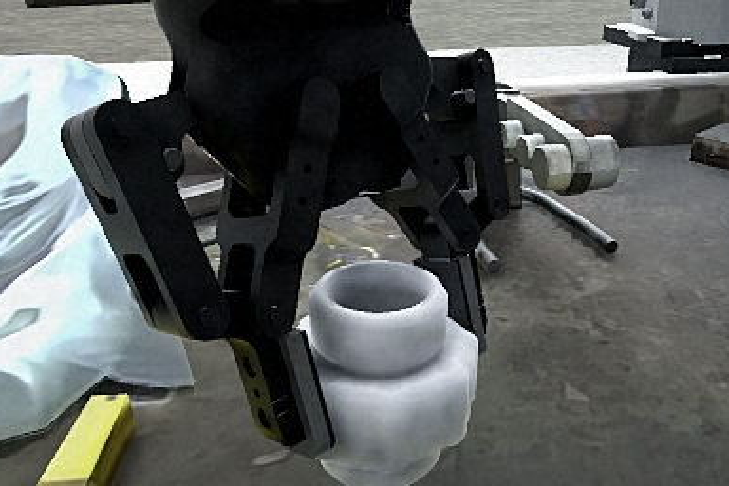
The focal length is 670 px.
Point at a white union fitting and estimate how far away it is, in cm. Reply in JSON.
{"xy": [412, 392], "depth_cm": 19.4}
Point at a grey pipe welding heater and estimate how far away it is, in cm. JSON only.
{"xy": [598, 166], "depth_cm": 46.3}
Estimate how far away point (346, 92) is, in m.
0.192
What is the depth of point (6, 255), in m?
0.459
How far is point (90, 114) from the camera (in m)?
0.146
